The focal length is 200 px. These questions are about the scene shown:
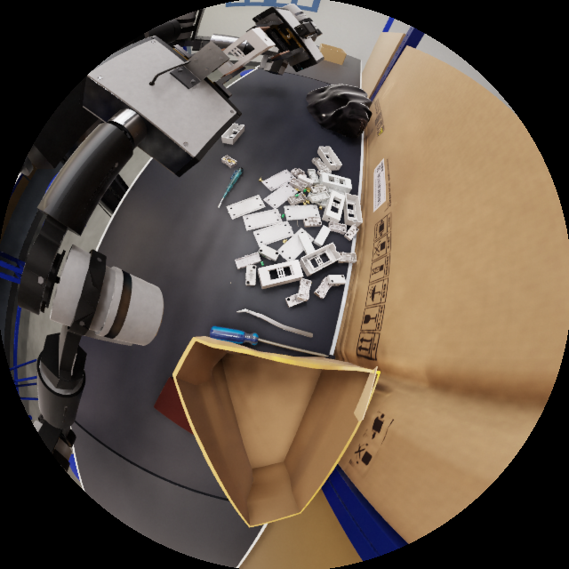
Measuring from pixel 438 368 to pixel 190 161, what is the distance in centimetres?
28.9

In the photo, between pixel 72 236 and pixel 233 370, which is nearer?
pixel 233 370

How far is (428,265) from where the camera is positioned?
0.19m

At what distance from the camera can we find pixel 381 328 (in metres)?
0.25

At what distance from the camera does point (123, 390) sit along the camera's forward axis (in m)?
0.28

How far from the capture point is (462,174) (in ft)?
0.46

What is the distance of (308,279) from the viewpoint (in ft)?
1.27

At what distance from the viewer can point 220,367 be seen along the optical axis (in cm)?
30.9

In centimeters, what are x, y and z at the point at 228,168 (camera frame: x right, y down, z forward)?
(-13.8, -28.4, 41.6)

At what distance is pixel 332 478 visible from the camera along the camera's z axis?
160 millimetres

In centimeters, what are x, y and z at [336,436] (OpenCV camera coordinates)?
(6.3, 18.5, 18.7)

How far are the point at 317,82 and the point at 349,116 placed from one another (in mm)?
585

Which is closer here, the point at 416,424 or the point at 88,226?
the point at 416,424

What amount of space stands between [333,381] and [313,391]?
0.07 metres

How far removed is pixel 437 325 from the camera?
6.13 inches

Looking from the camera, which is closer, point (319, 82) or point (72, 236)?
point (319, 82)

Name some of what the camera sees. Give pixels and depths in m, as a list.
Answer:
- white slotted housing (336, 217): 0.401 m
- black bag (351, 104): 0.402 m

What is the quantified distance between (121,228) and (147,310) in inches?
15.34
